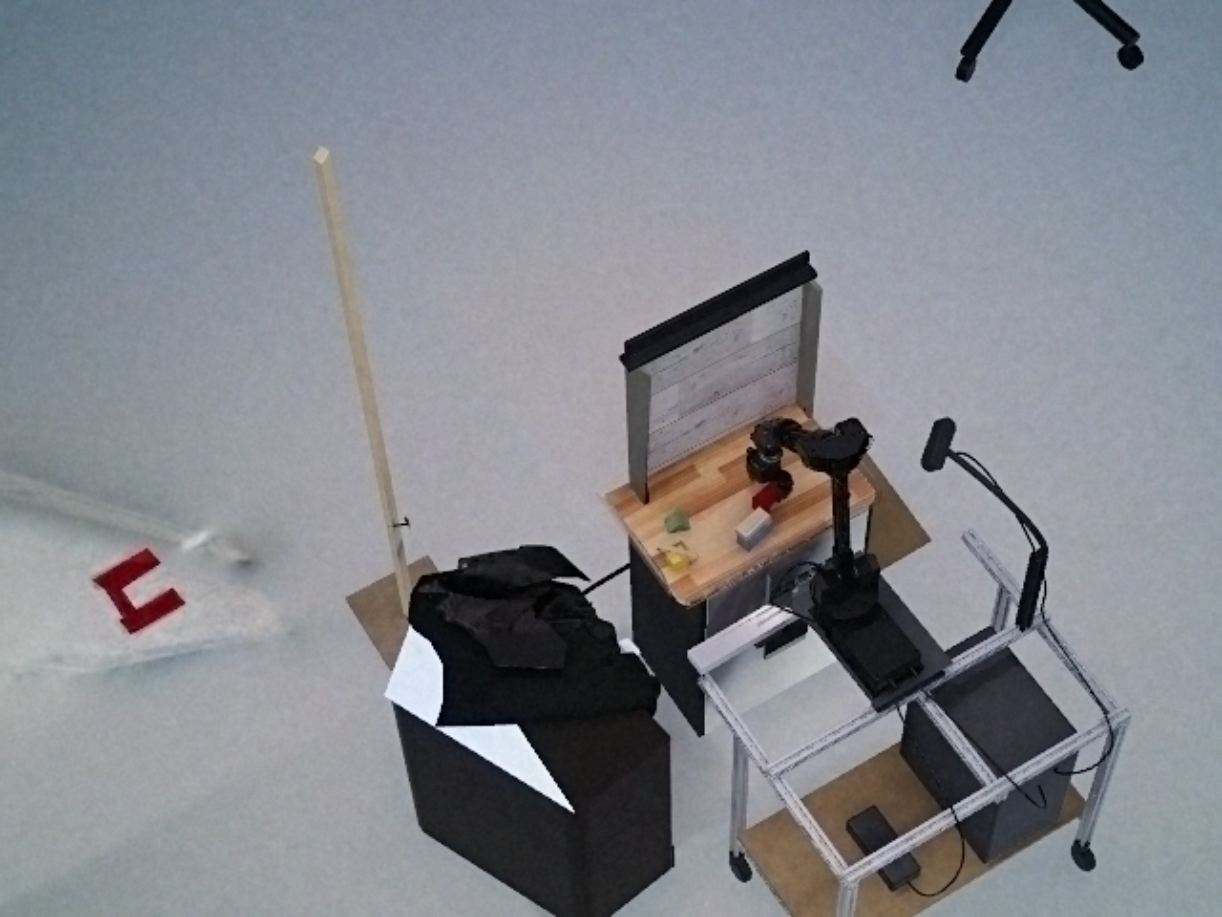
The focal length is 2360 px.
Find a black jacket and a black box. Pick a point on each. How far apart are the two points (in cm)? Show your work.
Black jacket: pixel (506, 598), depth ≈ 387.7 cm
Black box: pixel (579, 809), depth ≈ 371.8 cm
Offset across the image ≈ 34.3 cm
Depth offset = 387.7 − 371.8 = 15.9 cm
Straight-line distance = √(offset across the image² + depth offset²) = √(34.3² + 15.9²) = 37.8 cm
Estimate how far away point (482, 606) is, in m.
3.86
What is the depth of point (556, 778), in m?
3.74
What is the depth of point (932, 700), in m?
3.69
